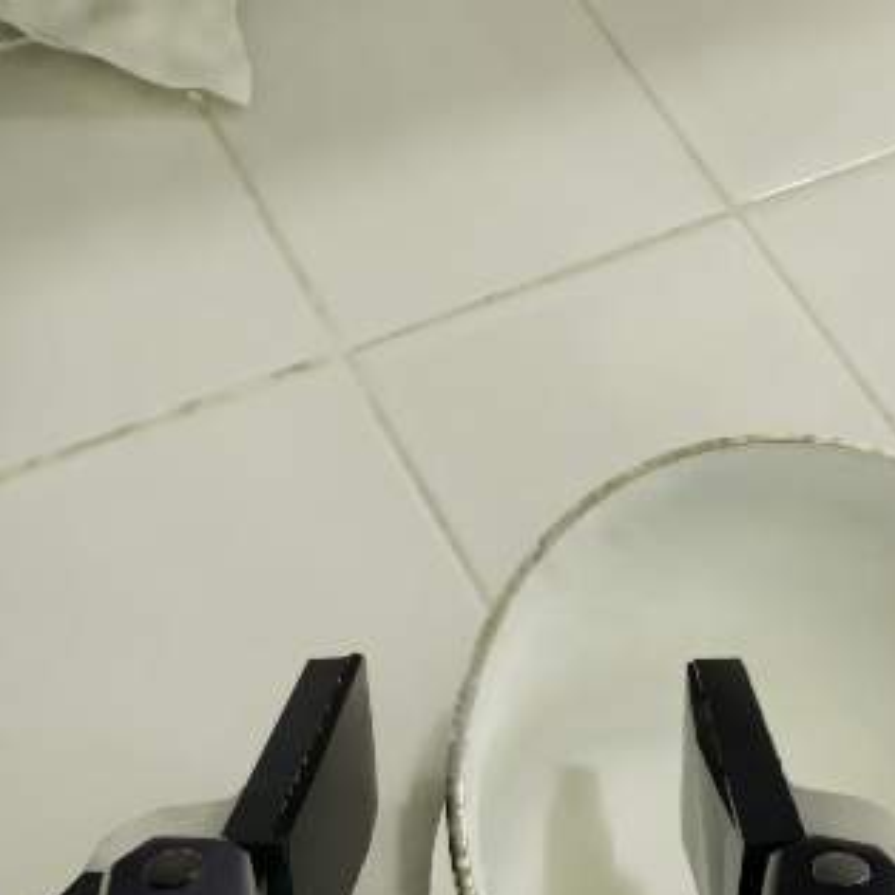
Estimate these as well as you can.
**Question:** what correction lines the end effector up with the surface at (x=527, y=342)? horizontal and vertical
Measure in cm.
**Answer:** 0.4 centimetres to the left / 1.9 centimetres up.

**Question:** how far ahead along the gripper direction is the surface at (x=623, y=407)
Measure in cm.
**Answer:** 13.3 centimetres.

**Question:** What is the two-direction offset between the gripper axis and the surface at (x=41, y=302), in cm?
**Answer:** 10.8 centimetres to the left / 3.1 centimetres up.

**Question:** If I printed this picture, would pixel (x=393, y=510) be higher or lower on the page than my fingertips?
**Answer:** Higher.

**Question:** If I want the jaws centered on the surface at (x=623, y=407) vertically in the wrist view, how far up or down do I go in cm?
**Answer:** 0.5 centimetres up.

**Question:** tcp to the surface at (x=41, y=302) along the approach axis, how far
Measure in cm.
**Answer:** 12.4 centimetres.

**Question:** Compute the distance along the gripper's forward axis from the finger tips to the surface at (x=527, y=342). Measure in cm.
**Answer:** 14.1 centimetres.

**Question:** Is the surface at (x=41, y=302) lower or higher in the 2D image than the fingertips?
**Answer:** Higher.

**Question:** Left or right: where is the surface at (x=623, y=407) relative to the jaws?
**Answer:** Right.

